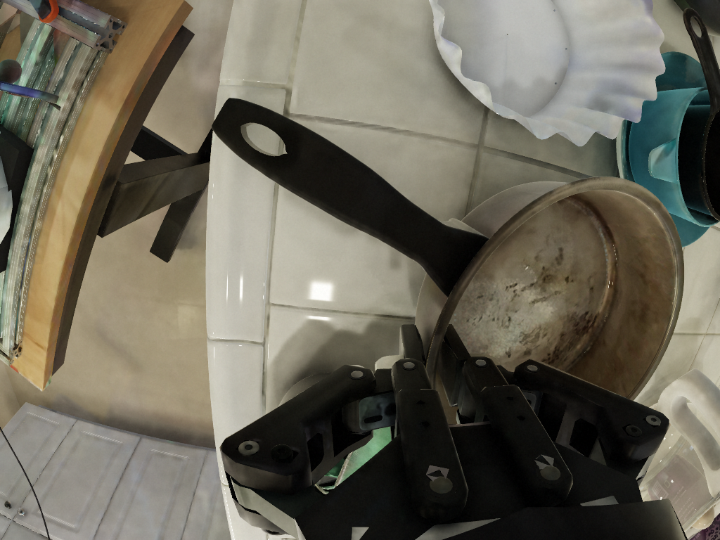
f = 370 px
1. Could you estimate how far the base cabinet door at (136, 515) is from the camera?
92.2 cm.
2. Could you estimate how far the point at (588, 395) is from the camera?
9.8 cm.
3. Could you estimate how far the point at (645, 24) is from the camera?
12.2 cm.
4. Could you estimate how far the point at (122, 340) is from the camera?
121.2 cm.
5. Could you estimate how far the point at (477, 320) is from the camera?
20.5 cm.
